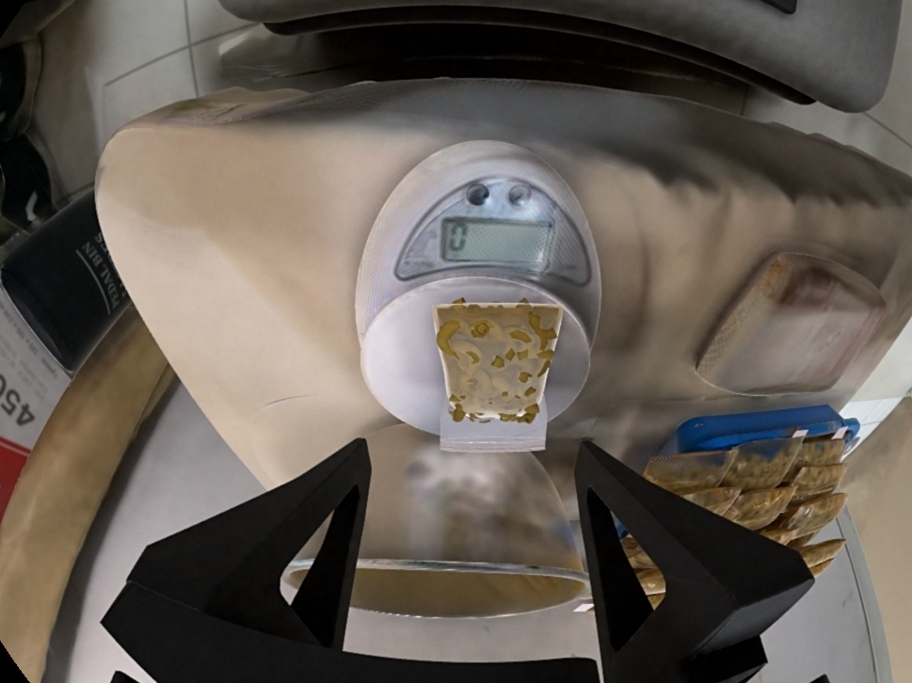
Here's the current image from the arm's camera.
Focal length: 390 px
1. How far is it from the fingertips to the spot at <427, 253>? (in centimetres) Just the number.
7.8
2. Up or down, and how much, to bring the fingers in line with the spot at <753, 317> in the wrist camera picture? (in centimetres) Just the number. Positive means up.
+2.3
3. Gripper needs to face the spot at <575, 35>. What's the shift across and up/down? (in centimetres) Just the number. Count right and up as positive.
+9.4, +22.2
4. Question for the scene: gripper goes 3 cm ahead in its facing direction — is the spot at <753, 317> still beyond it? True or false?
True
